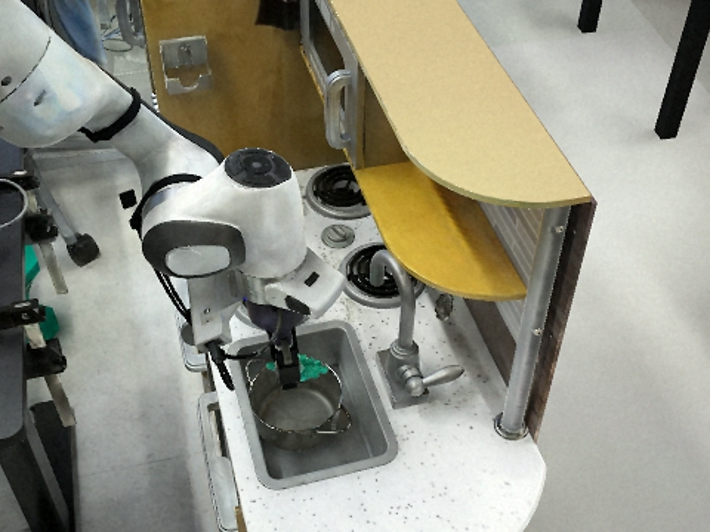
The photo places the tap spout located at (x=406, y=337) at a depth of 4.0 feet.
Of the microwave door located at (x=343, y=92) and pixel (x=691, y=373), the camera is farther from pixel (x=691, y=373).
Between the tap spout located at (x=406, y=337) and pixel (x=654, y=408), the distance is 3.1 feet.
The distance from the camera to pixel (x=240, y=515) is 3.8 feet.
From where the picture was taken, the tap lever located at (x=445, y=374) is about 4.0 feet away.
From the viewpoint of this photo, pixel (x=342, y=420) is 4.3 feet away.
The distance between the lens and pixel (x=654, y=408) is 6.4 feet.
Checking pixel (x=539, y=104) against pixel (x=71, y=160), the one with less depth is pixel (x=71, y=160).
